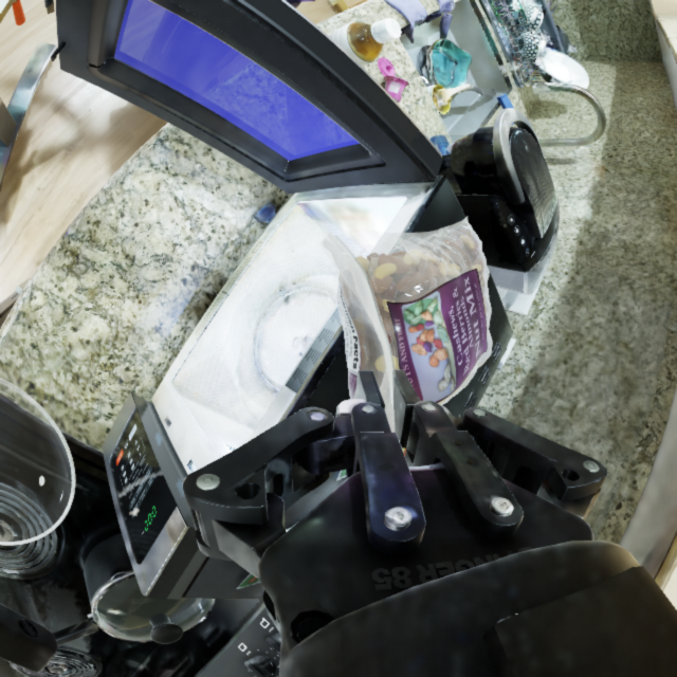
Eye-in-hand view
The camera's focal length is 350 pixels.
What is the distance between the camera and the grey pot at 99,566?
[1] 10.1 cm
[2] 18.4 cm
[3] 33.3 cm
3
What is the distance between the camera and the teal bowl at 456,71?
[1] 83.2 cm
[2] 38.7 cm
1
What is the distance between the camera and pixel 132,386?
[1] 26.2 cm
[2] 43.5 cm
2
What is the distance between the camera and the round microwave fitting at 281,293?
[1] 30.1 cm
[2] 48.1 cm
2
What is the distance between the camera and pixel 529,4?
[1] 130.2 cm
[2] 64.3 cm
2
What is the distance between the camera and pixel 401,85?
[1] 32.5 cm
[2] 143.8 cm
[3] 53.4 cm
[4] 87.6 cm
3
